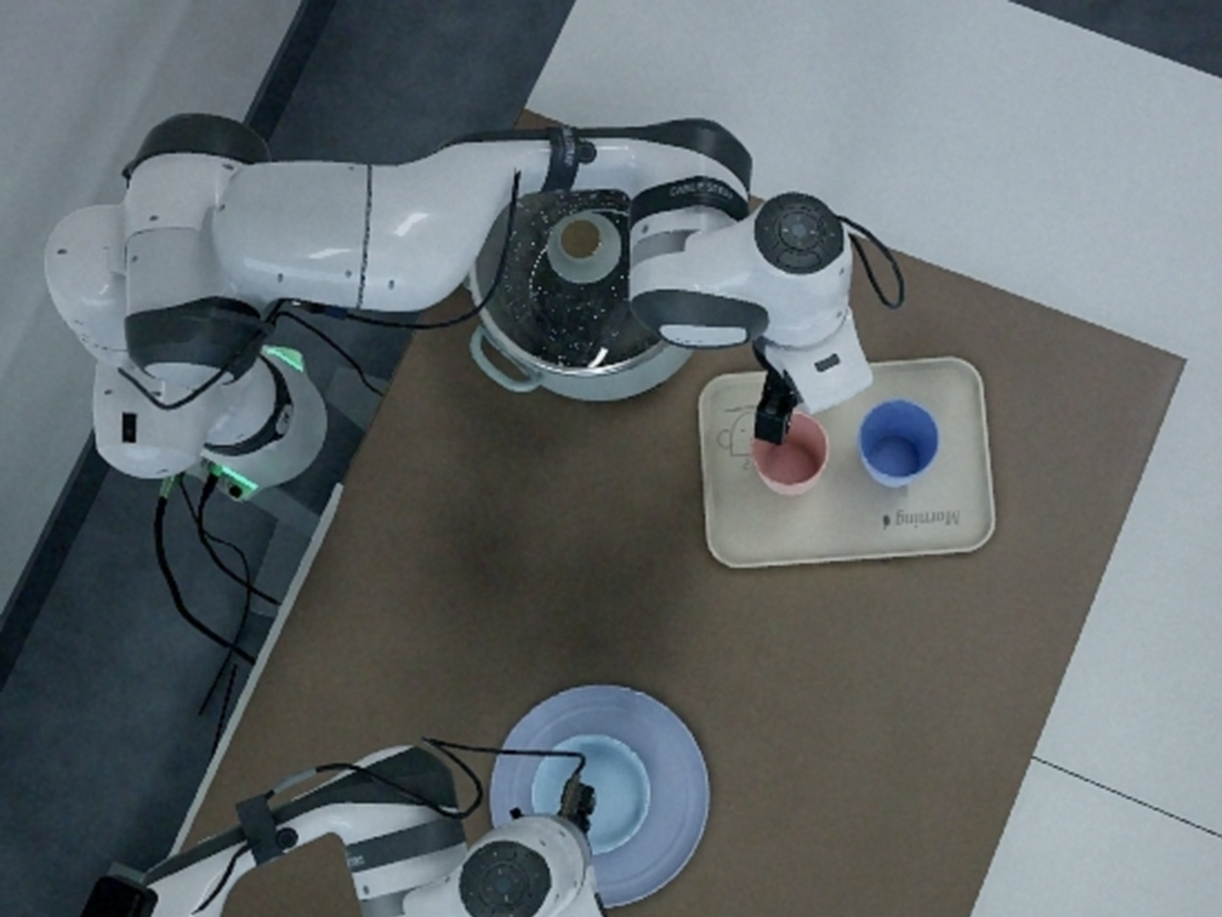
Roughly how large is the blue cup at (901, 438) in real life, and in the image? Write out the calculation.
Physical size ~ 8.6 cm
Edge pixels: (861, 459), (934, 423)
Size in the image = sqrt((934 - 861)**2 + (459 - 423)**2) = 81 px
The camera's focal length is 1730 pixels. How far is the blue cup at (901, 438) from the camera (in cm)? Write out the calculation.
Distance = focal length * physical size / size in the image = 1730 * 8.6 / 81 = 183.7 cm
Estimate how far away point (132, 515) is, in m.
2.670
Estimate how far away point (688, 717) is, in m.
1.815
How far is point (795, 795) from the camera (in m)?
1.794
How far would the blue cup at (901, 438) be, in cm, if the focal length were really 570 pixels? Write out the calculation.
Distance = focal length * physical size / size in the image = 570 * 8.6 / 81 = 60.5 cm
